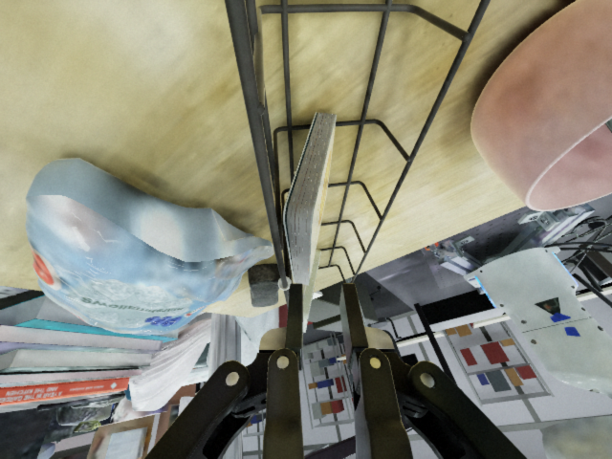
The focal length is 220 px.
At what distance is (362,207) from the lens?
276 mm

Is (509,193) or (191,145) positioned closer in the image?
(191,145)

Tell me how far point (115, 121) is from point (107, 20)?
0.187ft

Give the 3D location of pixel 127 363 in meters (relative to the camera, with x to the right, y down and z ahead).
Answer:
(-0.385, 0.290, 0.476)

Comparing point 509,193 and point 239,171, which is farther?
point 509,193

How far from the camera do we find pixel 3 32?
107mm

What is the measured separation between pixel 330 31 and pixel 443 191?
23.2cm

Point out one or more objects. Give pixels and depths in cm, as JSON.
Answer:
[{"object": "stacked book", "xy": [19, 339], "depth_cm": 32.6}, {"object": "black holder", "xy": [251, 32], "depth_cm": 8.6}, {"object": "small book", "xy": [306, 234], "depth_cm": 11.7}]

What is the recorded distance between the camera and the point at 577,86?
115 mm

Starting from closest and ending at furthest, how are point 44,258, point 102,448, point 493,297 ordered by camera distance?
point 44,258, point 493,297, point 102,448

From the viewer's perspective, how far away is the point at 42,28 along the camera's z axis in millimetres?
108

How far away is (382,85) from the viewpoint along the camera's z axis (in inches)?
6.33

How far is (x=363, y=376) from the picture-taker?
0.08 metres

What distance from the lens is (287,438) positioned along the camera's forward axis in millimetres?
65

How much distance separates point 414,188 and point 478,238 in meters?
0.38

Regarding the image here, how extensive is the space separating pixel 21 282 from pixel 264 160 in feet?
1.33

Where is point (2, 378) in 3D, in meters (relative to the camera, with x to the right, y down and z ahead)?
(-0.458, 0.224, 0.333)

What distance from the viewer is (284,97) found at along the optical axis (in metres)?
0.15
